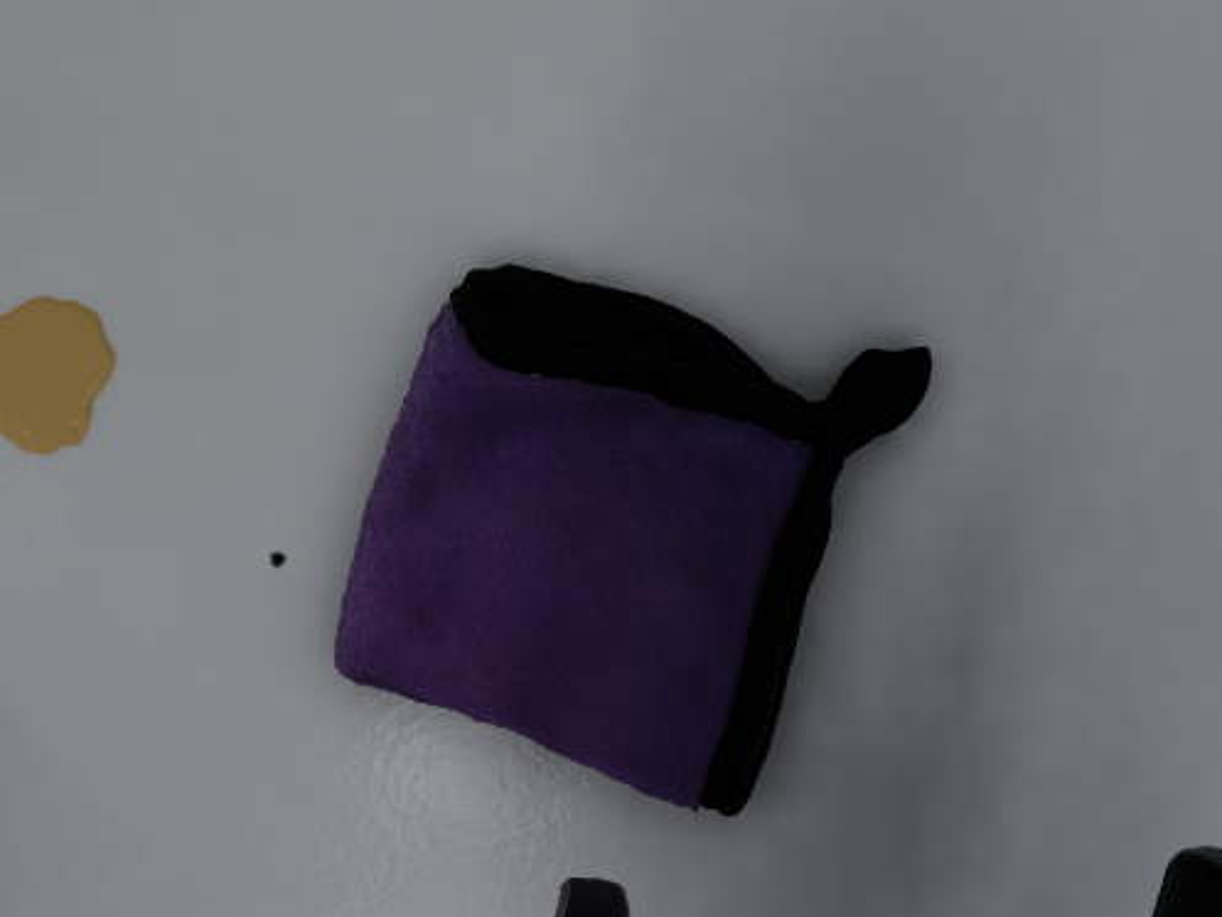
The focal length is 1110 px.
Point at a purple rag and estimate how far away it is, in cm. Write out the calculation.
Location: (596, 519)
Opposite edges: (531, 739), (693, 317)
Apparent span = sqrt((693 - 531)^2 + (739 - 317)^2) = 452 px
True span ≈ 11.3 cm
Depth = focal length * true span / apparent span = 1110 * 11.3 / 452 = 27.8 cm
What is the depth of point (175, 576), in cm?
28.4
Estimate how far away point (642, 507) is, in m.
0.265
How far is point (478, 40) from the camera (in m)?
0.287
